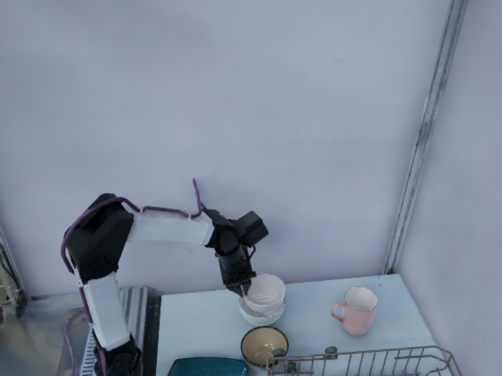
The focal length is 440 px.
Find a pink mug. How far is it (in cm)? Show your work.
Position in the image: (358, 315)
Opposite edges: (342, 324), (373, 291)
Size in pixels = sqrt((373 - 342)^2 + (324 - 291)^2) = 45 px
Real size ≈ 11.7 cm
Distance = focal length * real size / size in pixels = 440 * 11.7 / 45 = 114.4 cm
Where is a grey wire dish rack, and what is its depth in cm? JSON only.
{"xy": [291, 366], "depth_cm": 101.9}
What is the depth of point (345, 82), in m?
1.012
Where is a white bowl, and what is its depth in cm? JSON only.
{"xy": [264, 290], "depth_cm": 118.3}
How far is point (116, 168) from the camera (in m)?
1.011
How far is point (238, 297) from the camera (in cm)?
123.3
